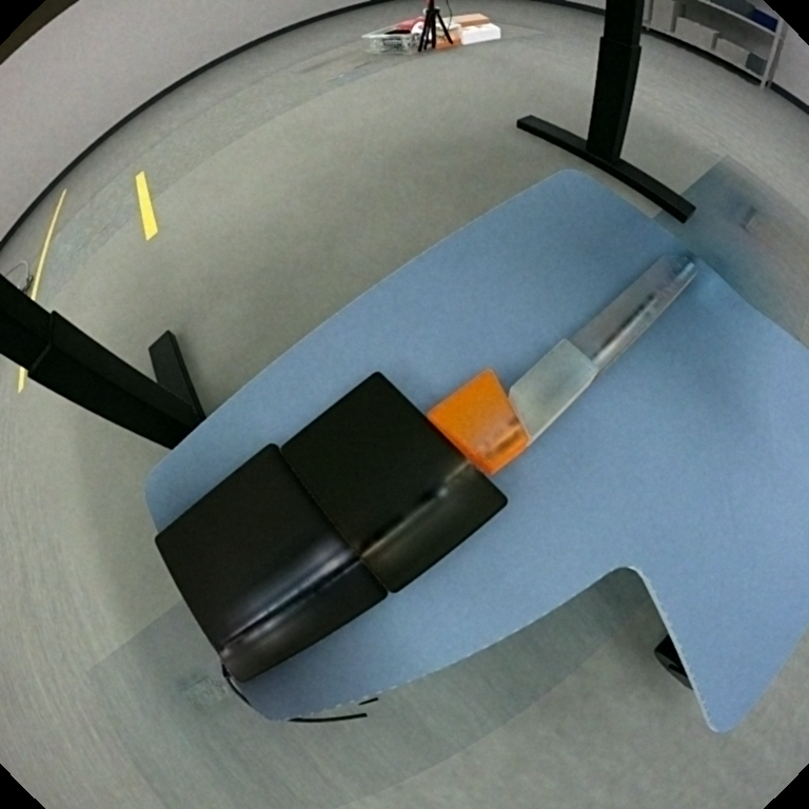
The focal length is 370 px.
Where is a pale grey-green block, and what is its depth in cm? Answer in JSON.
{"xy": [568, 382], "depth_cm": 32.3}
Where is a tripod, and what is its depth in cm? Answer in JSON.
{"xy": [433, 11], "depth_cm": 100.9}
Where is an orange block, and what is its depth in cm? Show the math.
Position in the image: (495, 422)
Edges: (457, 391), (508, 462)
Span in pixels = sqrt((508 - 457)**2 + (462 - 391)**2) = 87 px
Physical span ~ 8.0 cm
Distance from the camera = focal length * physical span / span in pixels = 370 * 8.0 / 87 = 34.0 cm
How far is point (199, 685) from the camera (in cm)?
44.6
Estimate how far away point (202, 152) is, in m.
1.179
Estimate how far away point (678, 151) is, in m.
0.754
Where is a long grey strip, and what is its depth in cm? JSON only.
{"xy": [602, 349], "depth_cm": 34.4}
